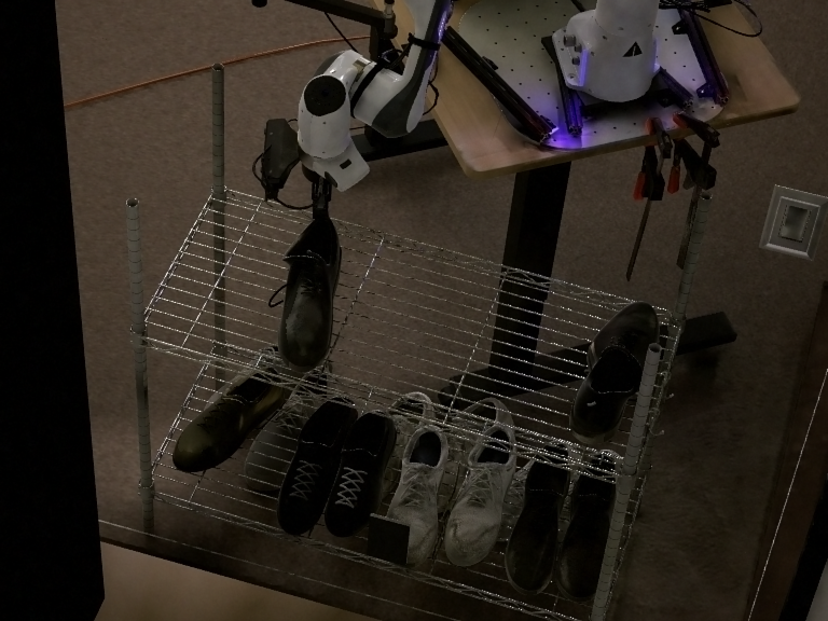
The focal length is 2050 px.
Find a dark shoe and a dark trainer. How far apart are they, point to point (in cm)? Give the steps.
Dark shoe: at (237, 422), depth ≈ 394.6 cm
Dark trainer: at (347, 492), depth ≈ 384.5 cm
Gap across the image ≈ 24.9 cm
Depth gap = 394.6 − 384.5 = 10.1 cm
Total distance = √(gap across the image² + depth gap²) = √(24.9² + 10.1²) = 26.9 cm
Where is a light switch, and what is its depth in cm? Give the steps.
Location: (797, 215)
Opposite edges: (766, 215), (822, 230)
Size in the image = √((822 − 766)² + (230 − 215)²) = 58 px
Physical size ≈ 8.1 cm
Depth = focal length × physical size ÷ size in the image = 2050 × 8.1 ÷ 58 = 286.3 cm
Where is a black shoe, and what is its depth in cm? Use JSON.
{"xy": [309, 289], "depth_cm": 357.7}
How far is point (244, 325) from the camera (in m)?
4.423
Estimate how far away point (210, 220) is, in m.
4.635
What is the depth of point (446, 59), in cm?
387.5
